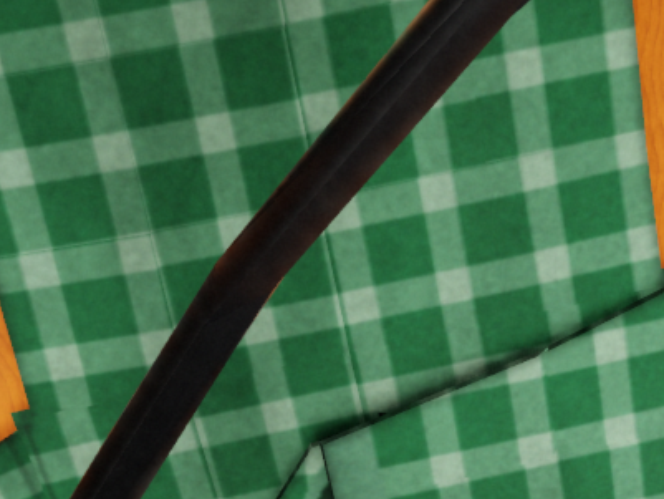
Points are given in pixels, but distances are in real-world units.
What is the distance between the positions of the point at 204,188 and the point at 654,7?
0.637 feet

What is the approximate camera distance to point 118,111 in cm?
20.6

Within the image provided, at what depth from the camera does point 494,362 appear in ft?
0.691

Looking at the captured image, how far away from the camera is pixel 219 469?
0.217 metres

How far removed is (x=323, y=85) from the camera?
204 millimetres

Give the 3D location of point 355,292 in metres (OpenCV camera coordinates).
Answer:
(0.010, 0.019, 0.210)

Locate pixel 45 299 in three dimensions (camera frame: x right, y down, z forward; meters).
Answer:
(-0.117, 0.022, 0.212)

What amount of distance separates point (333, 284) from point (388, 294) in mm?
23

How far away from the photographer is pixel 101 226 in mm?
210

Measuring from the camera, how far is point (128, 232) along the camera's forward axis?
0.210 metres

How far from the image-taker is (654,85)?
0.675ft

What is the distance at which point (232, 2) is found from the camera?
20.2 centimetres

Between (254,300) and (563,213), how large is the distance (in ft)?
0.635

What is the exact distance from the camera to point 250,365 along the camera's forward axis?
0.213m

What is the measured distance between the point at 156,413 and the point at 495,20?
0.133 feet

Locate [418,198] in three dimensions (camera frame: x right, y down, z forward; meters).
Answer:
(0.036, -0.020, 0.206)

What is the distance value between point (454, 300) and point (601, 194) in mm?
75

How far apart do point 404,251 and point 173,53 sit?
4.65 inches
